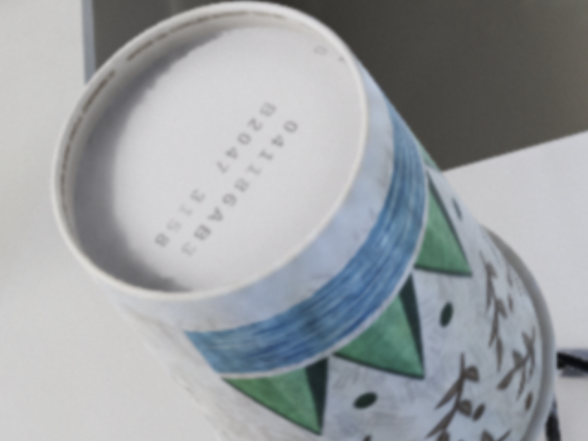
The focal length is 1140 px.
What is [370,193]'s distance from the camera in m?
0.186

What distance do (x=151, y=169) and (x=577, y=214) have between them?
38.9 cm

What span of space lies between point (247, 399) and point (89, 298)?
43.4cm

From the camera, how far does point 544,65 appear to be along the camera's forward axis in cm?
79.7

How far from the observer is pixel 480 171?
0.586 meters

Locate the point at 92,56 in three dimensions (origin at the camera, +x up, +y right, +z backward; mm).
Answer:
(106, -130, -725)

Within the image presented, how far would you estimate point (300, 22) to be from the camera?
0.664 ft

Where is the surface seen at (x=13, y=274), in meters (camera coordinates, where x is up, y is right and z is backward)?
(-0.032, -0.163, -0.659)

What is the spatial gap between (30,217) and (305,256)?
0.517 meters

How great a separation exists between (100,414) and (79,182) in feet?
1.347

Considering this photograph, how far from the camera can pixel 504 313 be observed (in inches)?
9.76

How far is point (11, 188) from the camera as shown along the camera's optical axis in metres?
0.687

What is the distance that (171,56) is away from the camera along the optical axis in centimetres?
21.6

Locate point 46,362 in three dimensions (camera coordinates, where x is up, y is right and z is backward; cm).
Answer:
(-7.8, -13.6, -62.5)

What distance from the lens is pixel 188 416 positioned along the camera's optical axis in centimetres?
58.3

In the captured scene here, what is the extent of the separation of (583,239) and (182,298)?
40.2cm

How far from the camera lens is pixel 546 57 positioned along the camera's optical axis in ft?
2.623
